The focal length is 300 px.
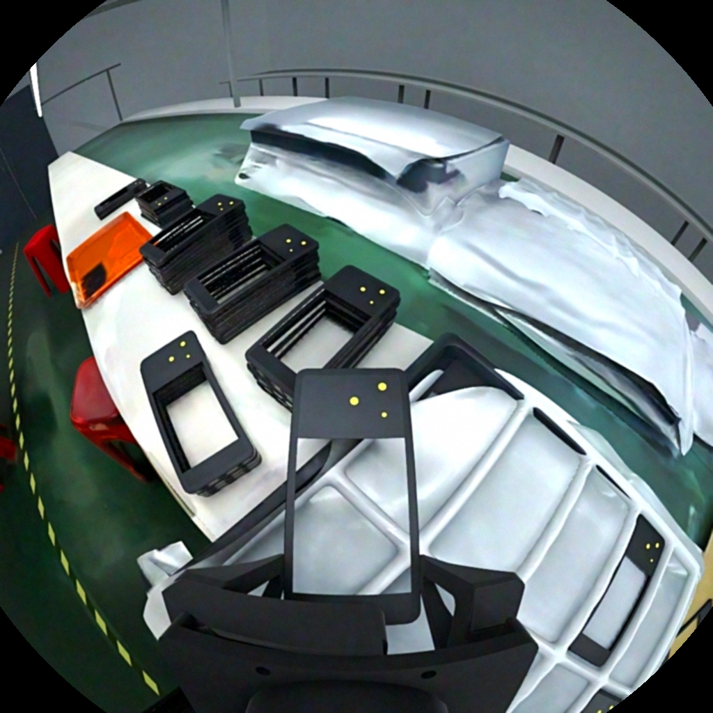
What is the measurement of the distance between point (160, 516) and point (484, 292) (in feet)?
3.865

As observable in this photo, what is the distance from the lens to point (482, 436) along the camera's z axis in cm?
25.0

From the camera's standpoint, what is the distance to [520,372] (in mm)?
359

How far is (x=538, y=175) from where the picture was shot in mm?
687

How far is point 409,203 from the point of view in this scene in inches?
17.21

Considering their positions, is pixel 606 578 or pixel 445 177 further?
pixel 445 177

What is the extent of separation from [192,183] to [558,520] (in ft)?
3.280

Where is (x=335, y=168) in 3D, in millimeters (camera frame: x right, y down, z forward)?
(-38, -346, 476)

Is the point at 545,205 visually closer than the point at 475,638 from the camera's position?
No

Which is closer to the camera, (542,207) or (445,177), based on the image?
(445,177)

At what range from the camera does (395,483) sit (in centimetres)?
22.9

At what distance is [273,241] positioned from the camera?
35.1cm

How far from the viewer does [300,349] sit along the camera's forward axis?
334mm

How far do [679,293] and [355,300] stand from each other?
2.498ft

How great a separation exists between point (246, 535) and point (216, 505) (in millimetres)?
67

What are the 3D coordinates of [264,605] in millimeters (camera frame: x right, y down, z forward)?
(-28, 75, 65)

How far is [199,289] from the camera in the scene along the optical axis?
1.008 ft
